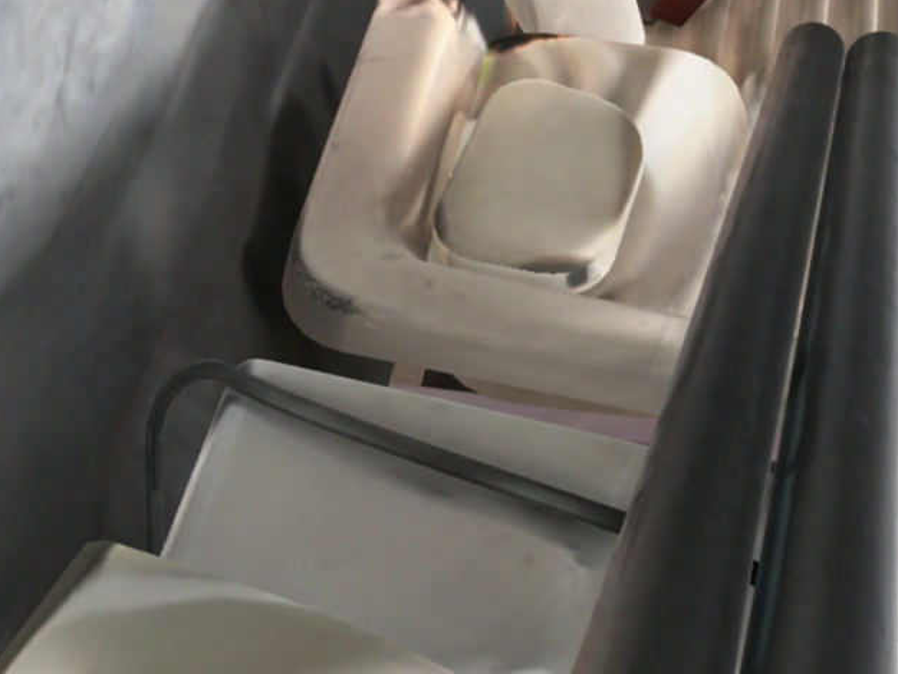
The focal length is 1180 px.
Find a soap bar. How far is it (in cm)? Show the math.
Position in the image: (569, 210)
Edges: (458, 160), (627, 217)
Size in pixels = √((627 − 458)² + (217 − 160)²) = 178 px
Physical size ≈ 7.1 cm
Depth = focal length × physical size / size in pixels = 1180 × 7.1 / 178 = 47.1 cm
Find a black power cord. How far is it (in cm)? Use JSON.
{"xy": [155, 497], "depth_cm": 40.3}
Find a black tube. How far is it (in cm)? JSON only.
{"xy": [673, 625], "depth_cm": 24.2}
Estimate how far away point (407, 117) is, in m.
0.449
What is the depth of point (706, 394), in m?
0.313
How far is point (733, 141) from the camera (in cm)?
50.9
